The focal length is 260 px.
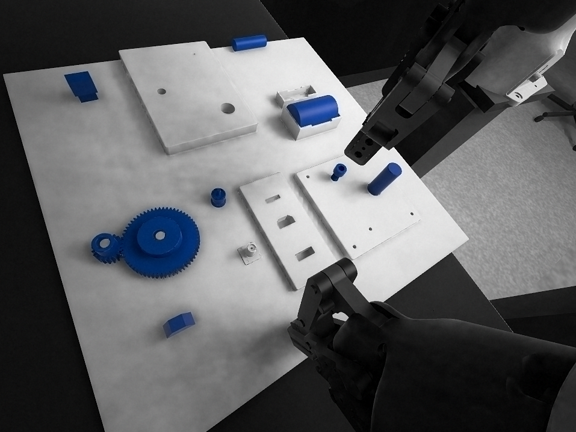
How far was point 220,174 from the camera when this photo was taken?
277 millimetres

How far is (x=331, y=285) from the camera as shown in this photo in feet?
0.433

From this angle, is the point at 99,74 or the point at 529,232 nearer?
the point at 99,74

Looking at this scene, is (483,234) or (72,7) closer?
(72,7)

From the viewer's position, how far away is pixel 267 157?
0.301 metres

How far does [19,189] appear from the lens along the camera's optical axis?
0.747ft

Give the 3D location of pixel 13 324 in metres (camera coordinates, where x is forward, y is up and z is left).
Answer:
(0.188, -0.078, 0.198)

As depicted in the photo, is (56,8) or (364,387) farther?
(56,8)

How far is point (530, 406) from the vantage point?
6.3cm

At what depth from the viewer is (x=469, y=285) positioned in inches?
11.83

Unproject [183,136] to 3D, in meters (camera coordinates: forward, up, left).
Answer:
(0.269, 0.082, 0.108)

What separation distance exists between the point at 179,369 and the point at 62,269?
121 mm

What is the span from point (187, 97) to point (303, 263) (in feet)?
0.732

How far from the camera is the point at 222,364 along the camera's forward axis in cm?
20.5

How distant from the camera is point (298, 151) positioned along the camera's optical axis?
31.6 cm

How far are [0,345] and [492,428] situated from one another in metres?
0.278
